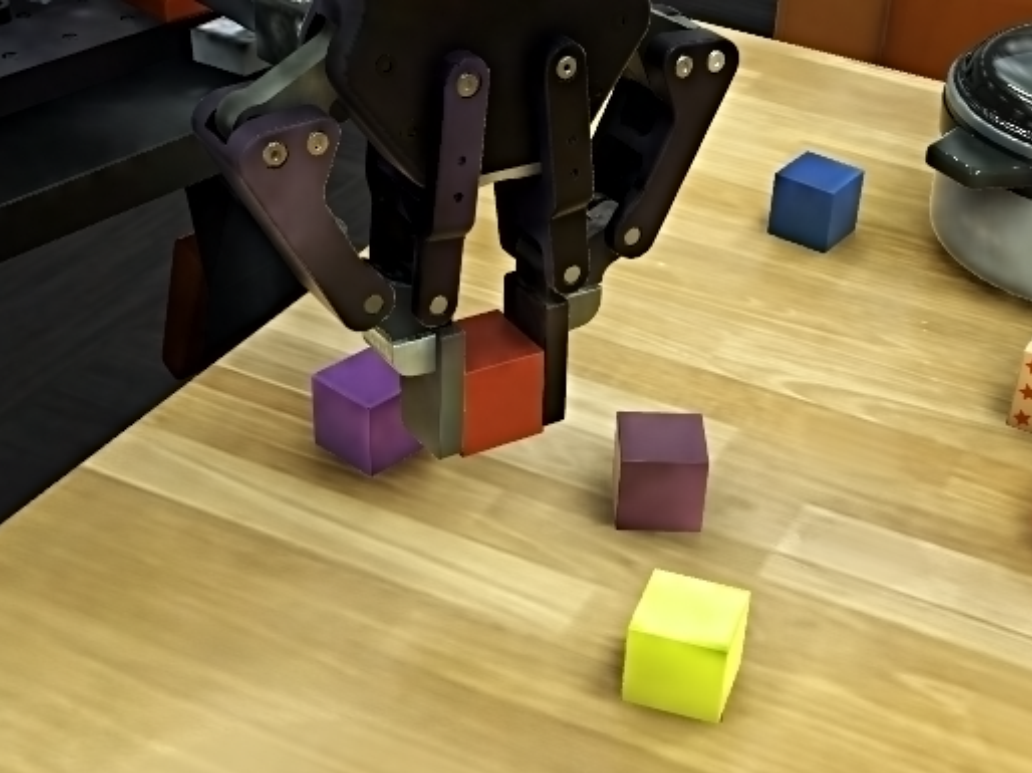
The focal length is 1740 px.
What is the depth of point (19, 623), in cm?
46.2
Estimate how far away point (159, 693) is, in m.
0.45
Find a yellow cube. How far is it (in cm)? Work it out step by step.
Position in the image: (685, 649)
Edges: (667, 710), (700, 580)
Apparent size = √((700 − 667)² + (710 − 580)²) = 134 px
True size ≈ 3.5 cm
Distance from the camera = focal length × true size / apparent size = 1740 × 3.5 / 134 = 45.4 cm
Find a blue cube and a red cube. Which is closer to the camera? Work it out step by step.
Blue cube: pixel (820, 195), depth ≈ 64.2 cm
Red cube: pixel (496, 378), depth ≈ 44.7 cm
Depths: 44.7 < 64.2
Answer: red cube
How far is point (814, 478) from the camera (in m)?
0.54
